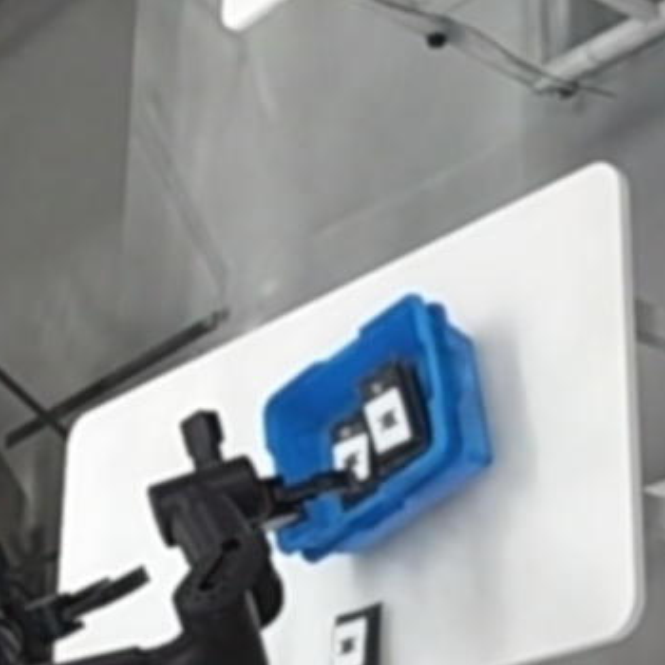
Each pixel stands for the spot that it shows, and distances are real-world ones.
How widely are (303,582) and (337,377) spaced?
289mm

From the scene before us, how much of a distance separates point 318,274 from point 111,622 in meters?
1.30

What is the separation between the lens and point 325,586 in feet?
9.29

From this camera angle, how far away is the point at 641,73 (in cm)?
376.3

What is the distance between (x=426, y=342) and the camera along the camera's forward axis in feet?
8.63

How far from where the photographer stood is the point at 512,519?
2.59m

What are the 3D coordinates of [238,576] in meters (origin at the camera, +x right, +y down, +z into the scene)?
(-0.094, 0.243, 2.134)

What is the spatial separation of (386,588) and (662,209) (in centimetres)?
114.6

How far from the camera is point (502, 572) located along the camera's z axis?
2.57 metres

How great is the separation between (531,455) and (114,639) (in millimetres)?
875

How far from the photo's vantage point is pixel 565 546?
2.50 m

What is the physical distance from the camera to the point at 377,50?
173.40 inches

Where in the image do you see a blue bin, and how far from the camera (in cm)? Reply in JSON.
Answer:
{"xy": [356, 540], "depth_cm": 273.9}

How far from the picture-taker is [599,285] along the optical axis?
2.58 m

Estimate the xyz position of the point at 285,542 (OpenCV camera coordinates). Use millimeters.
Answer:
(-59, 268, 2739)
